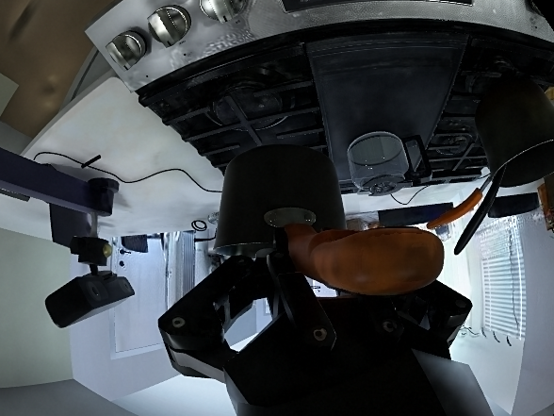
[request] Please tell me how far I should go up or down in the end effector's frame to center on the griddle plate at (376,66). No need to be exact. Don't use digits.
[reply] seven inches up
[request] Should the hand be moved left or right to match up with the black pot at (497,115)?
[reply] right
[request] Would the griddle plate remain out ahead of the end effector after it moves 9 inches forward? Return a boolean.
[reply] false
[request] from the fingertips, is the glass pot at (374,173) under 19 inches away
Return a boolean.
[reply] true
